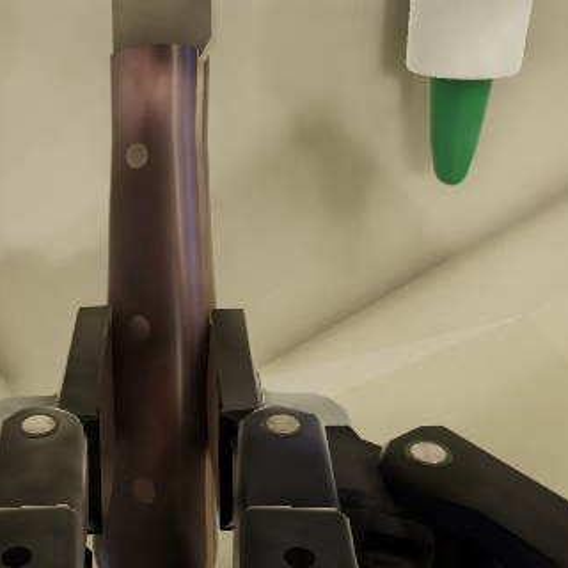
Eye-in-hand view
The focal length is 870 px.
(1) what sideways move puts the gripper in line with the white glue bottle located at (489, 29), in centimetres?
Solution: 7.1 centimetres to the right
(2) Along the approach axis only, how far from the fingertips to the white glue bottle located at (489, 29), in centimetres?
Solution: 5.3 centimetres
